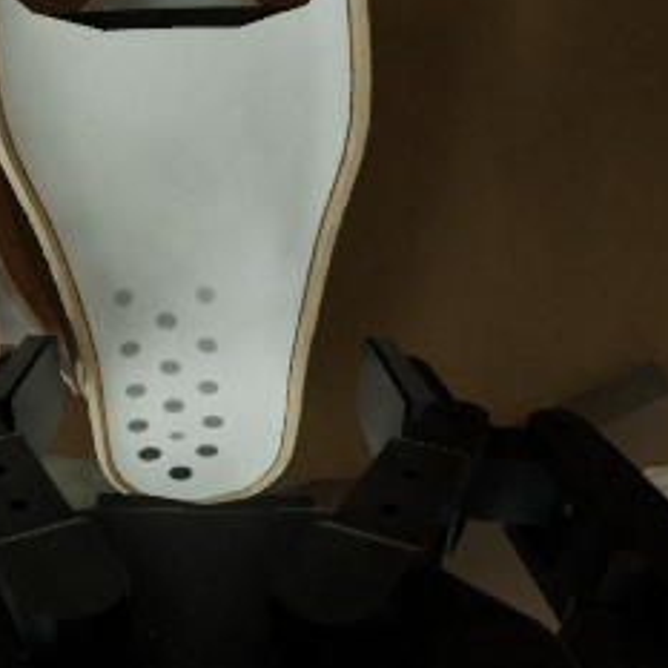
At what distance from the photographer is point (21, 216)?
209 millimetres

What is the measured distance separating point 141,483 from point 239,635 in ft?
0.487

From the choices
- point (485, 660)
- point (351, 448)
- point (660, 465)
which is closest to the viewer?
point (485, 660)

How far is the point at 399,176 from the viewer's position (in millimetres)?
223

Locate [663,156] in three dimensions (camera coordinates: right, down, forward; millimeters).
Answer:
(139, -67, 236)

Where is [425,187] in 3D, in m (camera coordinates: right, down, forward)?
(0.034, -0.052, 0.228)

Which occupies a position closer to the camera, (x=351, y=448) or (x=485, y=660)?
(x=485, y=660)

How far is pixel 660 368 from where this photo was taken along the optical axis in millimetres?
311

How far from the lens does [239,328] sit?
0.160m

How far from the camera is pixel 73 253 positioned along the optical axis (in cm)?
13.3

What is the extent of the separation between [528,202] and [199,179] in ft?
0.487

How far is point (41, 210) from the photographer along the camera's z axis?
0.123m

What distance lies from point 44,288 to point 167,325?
9.9 cm

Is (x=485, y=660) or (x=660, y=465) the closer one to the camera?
(x=485, y=660)

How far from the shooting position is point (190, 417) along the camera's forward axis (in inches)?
7.19

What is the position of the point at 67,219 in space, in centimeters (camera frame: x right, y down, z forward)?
(-5.8, -2.4, 12.9)

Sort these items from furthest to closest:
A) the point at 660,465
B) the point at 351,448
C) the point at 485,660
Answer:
the point at 660,465, the point at 351,448, the point at 485,660

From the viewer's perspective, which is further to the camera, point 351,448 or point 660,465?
point 660,465

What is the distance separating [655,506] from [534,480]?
0.087 ft

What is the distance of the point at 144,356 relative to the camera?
0.532 feet

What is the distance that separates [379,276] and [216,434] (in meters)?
0.094

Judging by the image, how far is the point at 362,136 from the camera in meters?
0.125

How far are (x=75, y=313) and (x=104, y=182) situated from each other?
1.24 inches
